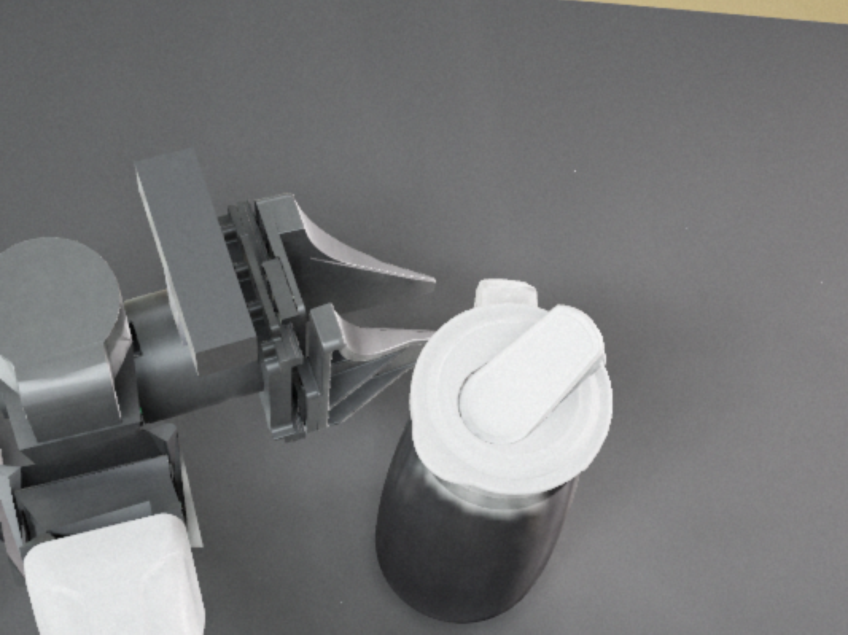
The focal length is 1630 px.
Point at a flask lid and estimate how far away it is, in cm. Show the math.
Pixel: (538, 414)
Endpoints: (410, 398), (612, 398)
Size in pixels = 612 − 410 = 202 px
True size ≈ 8.7 cm
Depth = focal length × true size / size in pixels = 1630 × 8.7 / 202 = 70.2 cm
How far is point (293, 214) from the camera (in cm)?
72.7
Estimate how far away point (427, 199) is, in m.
0.992
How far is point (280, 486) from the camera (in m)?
0.911
